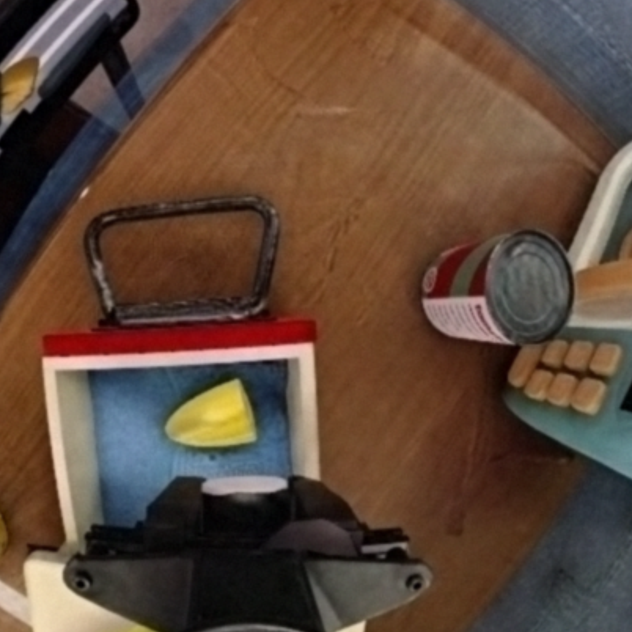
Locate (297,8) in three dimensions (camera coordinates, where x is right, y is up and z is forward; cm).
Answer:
(-0.6, 20.6, 27.5)

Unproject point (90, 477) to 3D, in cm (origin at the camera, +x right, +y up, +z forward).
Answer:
(-10.6, -8.0, 20.3)

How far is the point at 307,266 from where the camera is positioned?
0.277m

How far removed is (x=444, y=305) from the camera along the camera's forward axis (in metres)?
0.257

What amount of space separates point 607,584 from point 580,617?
26 millimetres

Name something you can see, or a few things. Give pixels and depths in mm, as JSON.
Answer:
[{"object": "open drawer", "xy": [73, 456], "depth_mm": 183}]

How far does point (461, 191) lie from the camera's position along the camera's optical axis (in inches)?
11.60

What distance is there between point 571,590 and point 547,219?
25.4cm

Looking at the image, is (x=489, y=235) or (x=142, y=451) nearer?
(x=142, y=451)

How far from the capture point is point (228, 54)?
0.877 feet

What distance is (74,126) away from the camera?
27.82 inches

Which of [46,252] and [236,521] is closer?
[236,521]

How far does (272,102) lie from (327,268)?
4.24 inches

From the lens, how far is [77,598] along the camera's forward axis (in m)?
0.159

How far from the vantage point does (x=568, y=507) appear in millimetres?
310

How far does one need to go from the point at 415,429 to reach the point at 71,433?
199 millimetres

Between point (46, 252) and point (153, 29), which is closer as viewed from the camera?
point (46, 252)

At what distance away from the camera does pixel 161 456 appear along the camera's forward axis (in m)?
0.221
